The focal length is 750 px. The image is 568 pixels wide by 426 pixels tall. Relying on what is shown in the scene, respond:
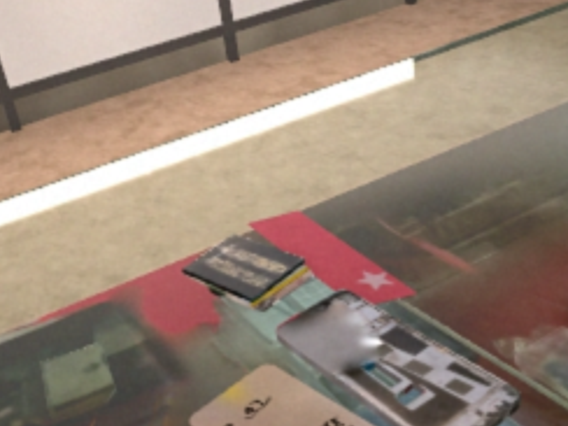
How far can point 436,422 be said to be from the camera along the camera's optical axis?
419 mm

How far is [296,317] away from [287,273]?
51 millimetres

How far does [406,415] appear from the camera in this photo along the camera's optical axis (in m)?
0.425

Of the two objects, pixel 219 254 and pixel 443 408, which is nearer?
pixel 443 408

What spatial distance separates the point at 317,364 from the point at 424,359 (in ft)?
0.212

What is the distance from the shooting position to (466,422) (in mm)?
416

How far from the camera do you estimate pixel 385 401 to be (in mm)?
436

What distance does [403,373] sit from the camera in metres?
0.455

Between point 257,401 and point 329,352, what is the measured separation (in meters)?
0.058

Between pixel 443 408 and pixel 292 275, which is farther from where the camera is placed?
pixel 292 275

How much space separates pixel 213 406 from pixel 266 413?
34 millimetres

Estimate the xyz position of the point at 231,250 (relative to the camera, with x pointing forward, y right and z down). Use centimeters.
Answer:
(59.1, -4.2, 2.9)

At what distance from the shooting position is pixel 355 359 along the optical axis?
470 millimetres

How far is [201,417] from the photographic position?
1.455ft

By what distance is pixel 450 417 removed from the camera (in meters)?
0.421

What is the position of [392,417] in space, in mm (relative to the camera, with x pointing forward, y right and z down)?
(423, 60, 114)
